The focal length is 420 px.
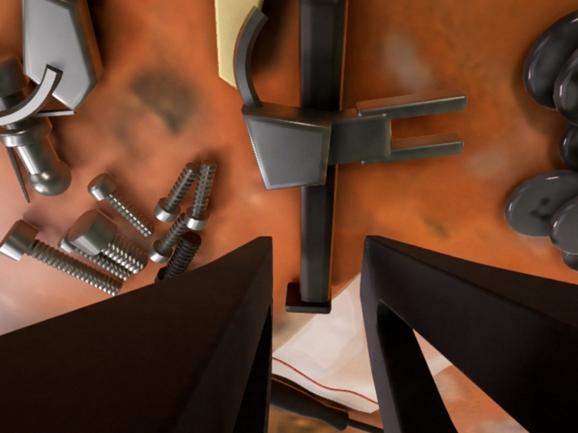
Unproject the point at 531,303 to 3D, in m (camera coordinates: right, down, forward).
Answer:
(0.019, 0.007, 0.033)

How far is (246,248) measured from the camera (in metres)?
0.064

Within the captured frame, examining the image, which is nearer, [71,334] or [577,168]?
[71,334]

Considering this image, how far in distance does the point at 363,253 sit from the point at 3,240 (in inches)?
3.06

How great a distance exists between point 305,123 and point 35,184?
0.055 metres

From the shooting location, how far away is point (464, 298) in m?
0.042

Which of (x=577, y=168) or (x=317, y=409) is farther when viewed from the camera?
(x=317, y=409)

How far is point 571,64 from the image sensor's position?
6.2cm

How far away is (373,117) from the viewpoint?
6.4 centimetres

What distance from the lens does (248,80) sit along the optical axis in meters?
0.062

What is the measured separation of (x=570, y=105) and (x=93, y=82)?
0.075 m

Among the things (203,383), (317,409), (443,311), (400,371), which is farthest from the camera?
(317,409)

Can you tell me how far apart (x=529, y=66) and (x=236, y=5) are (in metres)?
0.045

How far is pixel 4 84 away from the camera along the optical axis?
0.222 ft

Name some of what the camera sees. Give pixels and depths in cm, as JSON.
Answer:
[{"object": "long dark bar", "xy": [319, 34], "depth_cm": 6.0}, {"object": "small silver screw", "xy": [170, 210], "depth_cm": 8.7}]

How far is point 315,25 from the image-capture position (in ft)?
0.196

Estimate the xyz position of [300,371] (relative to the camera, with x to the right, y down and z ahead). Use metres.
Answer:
(0.003, 0.045, 0.122)

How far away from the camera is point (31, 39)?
0.062m
